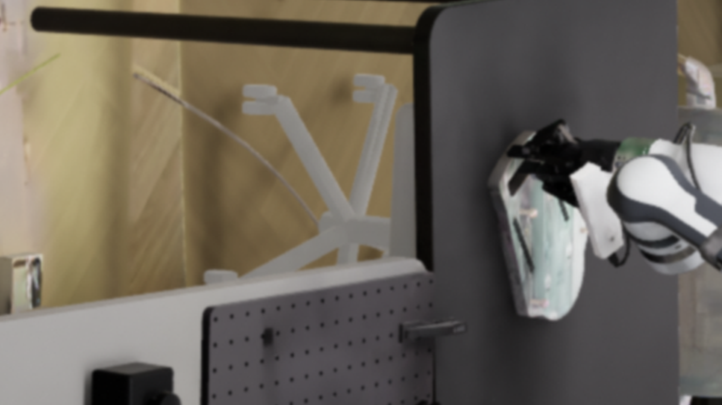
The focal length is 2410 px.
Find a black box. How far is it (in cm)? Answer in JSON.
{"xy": [118, 398], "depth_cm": 263.0}
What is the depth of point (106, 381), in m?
2.641
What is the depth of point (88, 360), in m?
2.656
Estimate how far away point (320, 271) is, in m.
3.007
